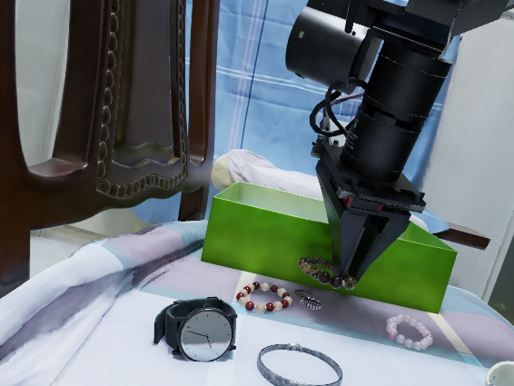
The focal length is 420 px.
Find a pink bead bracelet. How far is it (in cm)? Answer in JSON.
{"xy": [409, 343], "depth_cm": 36.0}
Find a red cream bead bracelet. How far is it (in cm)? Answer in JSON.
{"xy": [261, 309], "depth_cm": 36.0}
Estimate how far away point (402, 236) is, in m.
0.66
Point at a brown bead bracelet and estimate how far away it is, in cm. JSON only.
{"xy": [316, 271], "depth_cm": 38.5}
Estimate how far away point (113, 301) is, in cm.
31.6
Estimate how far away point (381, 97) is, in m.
0.33
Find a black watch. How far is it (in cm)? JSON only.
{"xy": [203, 317], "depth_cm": 26.5}
